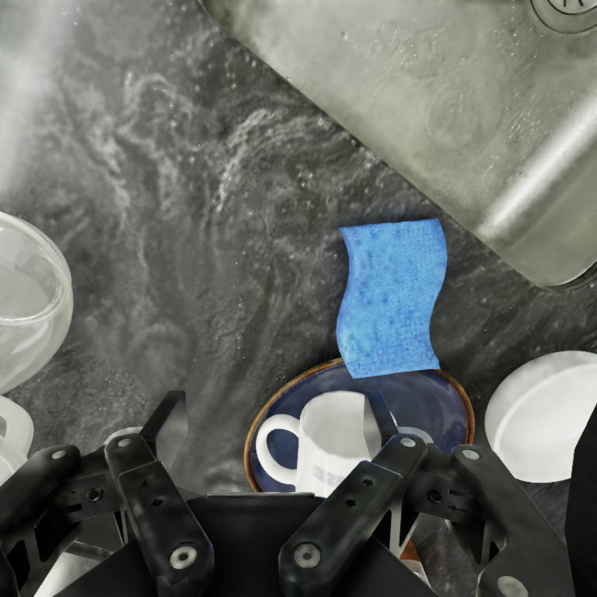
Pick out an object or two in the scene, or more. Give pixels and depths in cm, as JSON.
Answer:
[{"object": "blue sponge", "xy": [379, 312], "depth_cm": 27.2}]

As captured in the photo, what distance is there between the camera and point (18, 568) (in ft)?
0.319

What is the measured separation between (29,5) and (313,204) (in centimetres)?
19.7

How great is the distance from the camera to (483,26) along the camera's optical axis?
1.186 ft

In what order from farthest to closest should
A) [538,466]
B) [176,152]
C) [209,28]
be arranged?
[538,466] → [176,152] → [209,28]

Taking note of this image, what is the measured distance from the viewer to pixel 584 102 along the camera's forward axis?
1.296 ft

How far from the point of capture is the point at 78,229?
0.261 m

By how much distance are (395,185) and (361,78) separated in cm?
16.8

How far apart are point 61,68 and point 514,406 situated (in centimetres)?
39.9

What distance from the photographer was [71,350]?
0.989ft

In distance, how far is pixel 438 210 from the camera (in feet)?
0.924

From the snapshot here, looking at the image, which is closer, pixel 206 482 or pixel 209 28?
pixel 209 28

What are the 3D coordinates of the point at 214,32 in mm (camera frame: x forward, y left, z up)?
(220, 50, 158)

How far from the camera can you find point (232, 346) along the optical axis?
0.315m

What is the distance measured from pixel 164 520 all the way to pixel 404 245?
8.93 inches

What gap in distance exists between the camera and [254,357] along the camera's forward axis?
322 millimetres

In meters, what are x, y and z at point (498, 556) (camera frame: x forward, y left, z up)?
(0.080, -0.043, -0.056)

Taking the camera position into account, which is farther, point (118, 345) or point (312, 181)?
point (118, 345)
